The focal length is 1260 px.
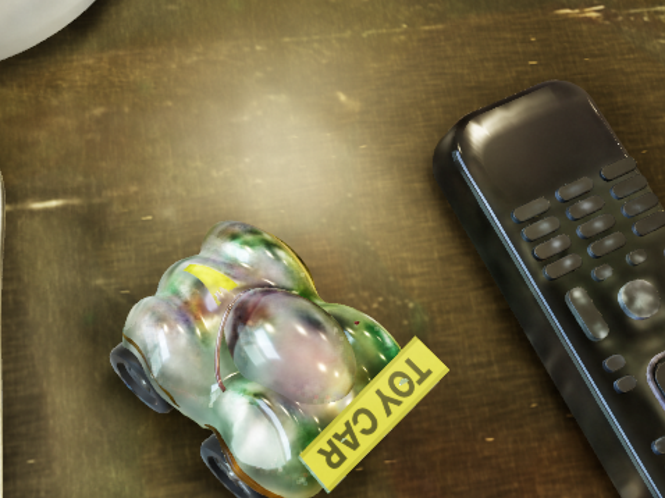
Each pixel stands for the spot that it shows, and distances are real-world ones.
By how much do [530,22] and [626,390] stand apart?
0.468 ft

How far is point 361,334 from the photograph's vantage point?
0.337m

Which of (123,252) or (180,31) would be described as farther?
(180,31)

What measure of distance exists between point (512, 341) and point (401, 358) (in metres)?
0.077

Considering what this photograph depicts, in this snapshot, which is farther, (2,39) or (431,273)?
(431,273)

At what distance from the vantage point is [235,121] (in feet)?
1.332

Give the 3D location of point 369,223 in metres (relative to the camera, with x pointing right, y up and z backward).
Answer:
(0.011, 0.008, -0.403)

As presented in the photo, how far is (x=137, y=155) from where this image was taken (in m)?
0.392

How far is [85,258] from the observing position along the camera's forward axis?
1.225 feet

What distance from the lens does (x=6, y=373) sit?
0.353 metres

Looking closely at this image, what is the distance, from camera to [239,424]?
0.328 metres

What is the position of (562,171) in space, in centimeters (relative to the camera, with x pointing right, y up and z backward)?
(7.2, 2.5, -40.7)

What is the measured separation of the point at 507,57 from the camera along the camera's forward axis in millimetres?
444

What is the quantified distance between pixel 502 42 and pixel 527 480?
15.5cm

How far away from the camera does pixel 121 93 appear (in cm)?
40.0

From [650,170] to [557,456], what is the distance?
11.1 centimetres
